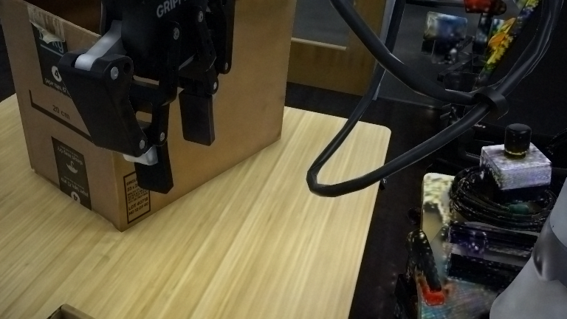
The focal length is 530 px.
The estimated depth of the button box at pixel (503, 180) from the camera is 74.3 cm.
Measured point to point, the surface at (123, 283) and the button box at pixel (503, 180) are 52.7 cm apart.
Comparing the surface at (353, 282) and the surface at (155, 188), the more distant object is the surface at (353, 282).
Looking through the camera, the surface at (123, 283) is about 60.7 cm away.
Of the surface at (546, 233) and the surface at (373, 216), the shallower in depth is the surface at (546, 233).
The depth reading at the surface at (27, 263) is 62.1 cm.
